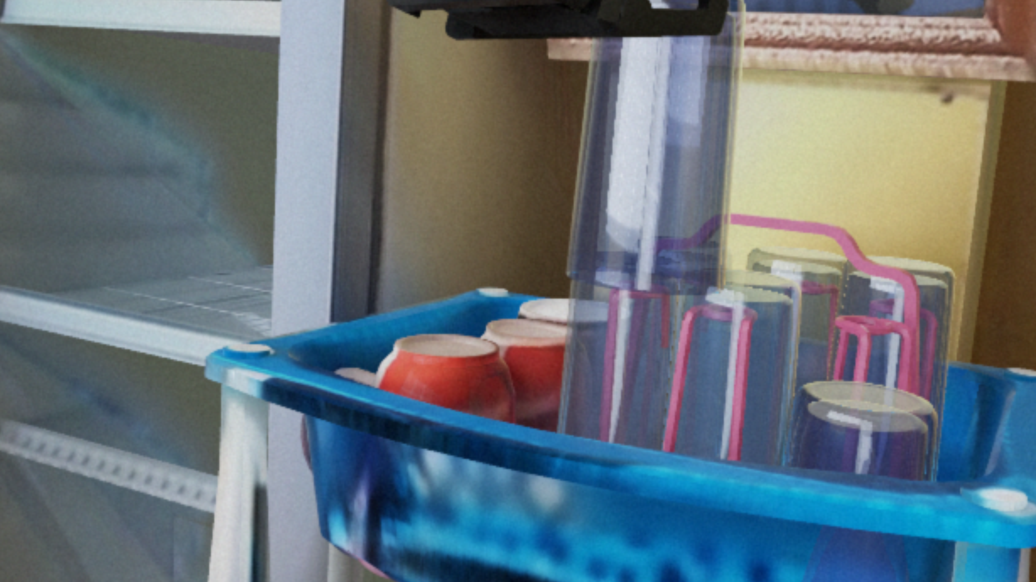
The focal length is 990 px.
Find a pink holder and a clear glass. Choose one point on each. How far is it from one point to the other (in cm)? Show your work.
Pink holder: pixel (911, 289), depth: about 51.9 cm
Clear glass: pixel (662, 118), depth: about 39.1 cm
Gap across the image: about 15.4 cm
Depth gap = 51.9 - 39.1 = 12.8 cm
Straight-line distance = sqrt(gap across the image^2 + depth gap^2) = sqrt(15.4^2 + 12.8^2) = 20.0 cm
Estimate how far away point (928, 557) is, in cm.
42.3
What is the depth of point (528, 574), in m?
0.459
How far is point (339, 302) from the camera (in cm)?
68.1
